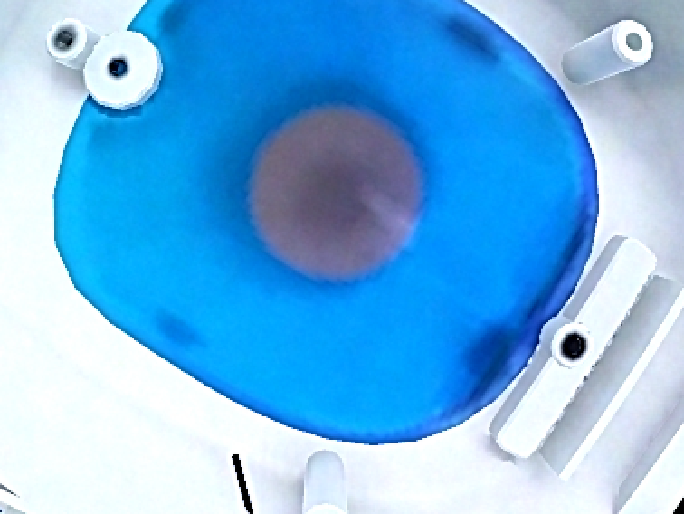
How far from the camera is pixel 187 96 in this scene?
0.073 meters

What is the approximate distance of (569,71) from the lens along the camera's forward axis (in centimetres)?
7.2

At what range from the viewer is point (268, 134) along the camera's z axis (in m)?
0.074

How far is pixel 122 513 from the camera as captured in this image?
0.205 ft

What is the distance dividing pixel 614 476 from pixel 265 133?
0.067 meters

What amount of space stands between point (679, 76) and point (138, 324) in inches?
2.94

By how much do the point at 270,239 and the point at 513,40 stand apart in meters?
0.040

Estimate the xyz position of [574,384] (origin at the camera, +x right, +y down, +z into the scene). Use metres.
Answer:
(0.030, 0.016, 0.073)

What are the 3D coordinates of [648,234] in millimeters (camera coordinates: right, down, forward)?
(41, -4, 75)

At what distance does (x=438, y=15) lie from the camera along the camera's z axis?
0.072 metres

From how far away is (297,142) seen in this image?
2.93 inches

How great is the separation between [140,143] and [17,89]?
0.019 metres

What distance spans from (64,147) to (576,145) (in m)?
0.065

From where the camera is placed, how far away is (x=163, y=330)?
0.075 m

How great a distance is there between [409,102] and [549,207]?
0.022 metres

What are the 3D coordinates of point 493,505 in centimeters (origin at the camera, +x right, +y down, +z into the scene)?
(2.0, 3.3, 7.5)

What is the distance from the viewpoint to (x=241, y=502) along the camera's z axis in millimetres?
72

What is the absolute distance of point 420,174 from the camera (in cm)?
7.5
